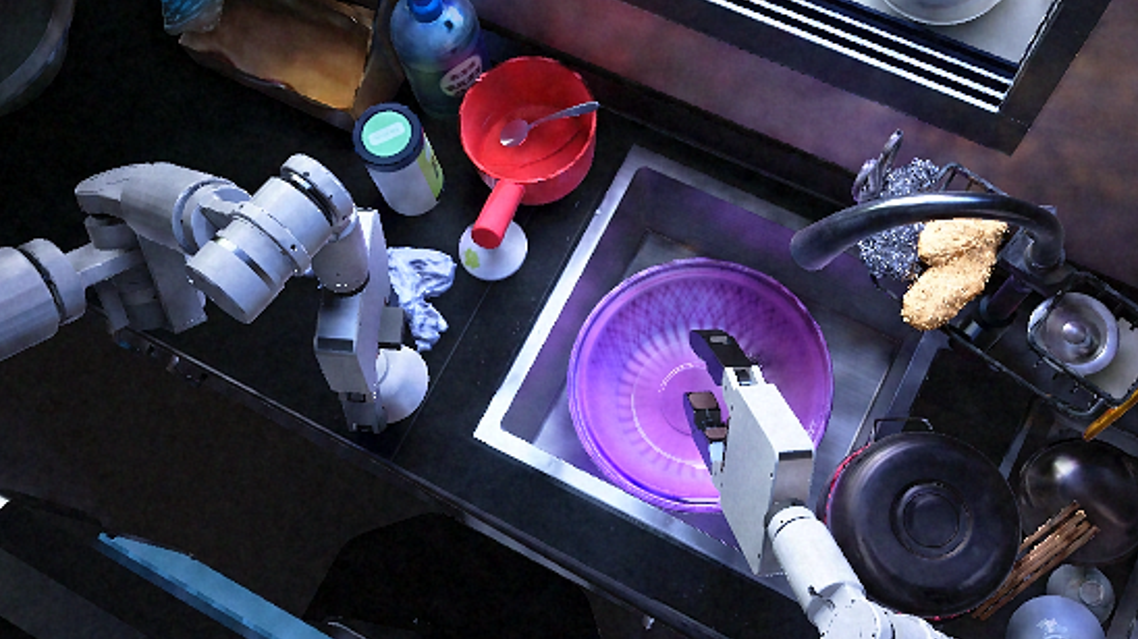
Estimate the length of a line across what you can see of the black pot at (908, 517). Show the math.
Physical span ≈ 22.8 cm
Edge pixels: (844, 458), (998, 588)
Span in pixels = √((998 - 844)² + (588 - 458)²) = 202 px
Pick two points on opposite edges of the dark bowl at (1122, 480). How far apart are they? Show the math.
Physical span ≈ 15.6 cm
Edge pixels: (1070, 437), (1102, 566)
Span in pixels = √((1102 - 1070)² + (566 - 437)²) = 133 px
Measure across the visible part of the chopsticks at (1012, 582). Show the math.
Physical span ≈ 17.8 cm
Edge pixels: (971, 616), (1087, 522)
Span in pixels = √((1087 - 971)² + (616 - 522)²) = 149 px
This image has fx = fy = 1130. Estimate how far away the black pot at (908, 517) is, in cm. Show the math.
Depth = focal length · physical span / span in pixels = 1130 · 22.8 / 202 = 127.5 cm
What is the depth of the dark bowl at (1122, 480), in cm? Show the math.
Depth = focal length · physical span / span in pixels = 1130 · 15.6 / 133 = 132.5 cm
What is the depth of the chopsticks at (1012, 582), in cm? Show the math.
Depth = focal length · physical span / span in pixels = 1130 · 17.8 / 149 = 135.0 cm
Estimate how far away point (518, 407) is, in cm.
146.8
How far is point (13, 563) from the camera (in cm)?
65.7
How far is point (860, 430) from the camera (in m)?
1.564
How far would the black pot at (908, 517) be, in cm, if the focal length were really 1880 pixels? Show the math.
Depth = focal length · physical span / span in pixels = 1880 · 22.8 / 202 = 212.2 cm
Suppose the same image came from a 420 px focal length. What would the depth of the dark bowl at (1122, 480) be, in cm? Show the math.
Depth = focal length · physical span / span in pixels = 420 · 15.6 / 133 = 49.3 cm
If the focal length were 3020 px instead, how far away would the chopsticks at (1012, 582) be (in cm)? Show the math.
Depth = focal length · physical span / span in pixels = 3020 · 17.8 / 149 = 360.8 cm
